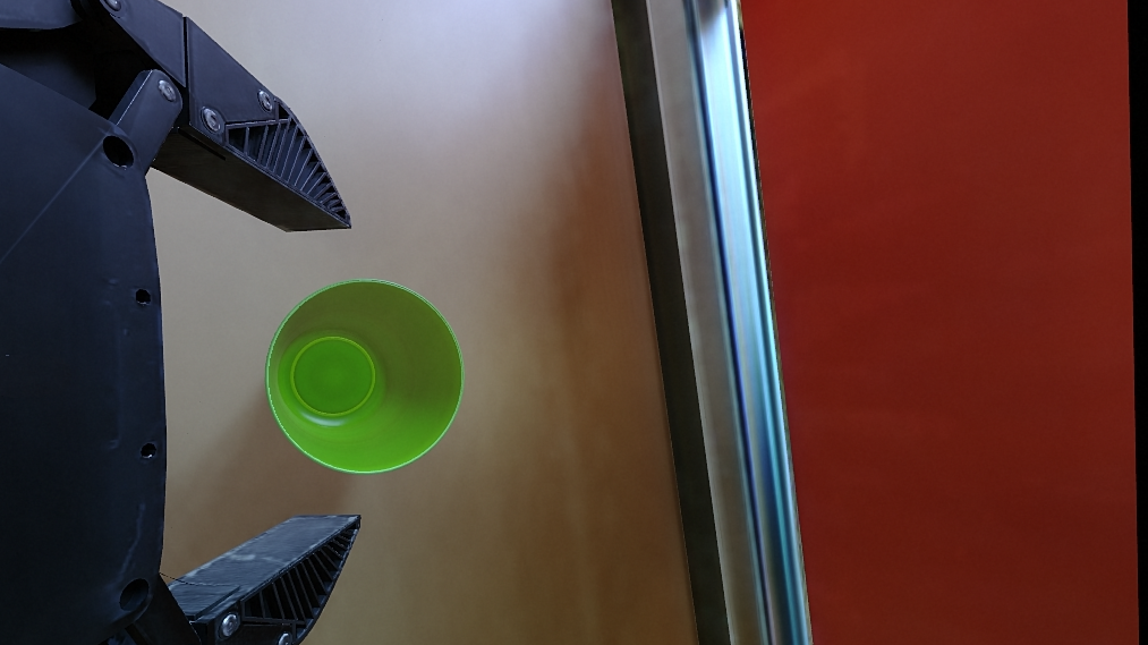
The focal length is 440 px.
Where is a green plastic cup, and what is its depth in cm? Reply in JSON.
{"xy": [394, 359], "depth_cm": 24.9}
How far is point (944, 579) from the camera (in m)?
0.301
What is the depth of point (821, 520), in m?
0.359
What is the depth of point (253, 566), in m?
0.124
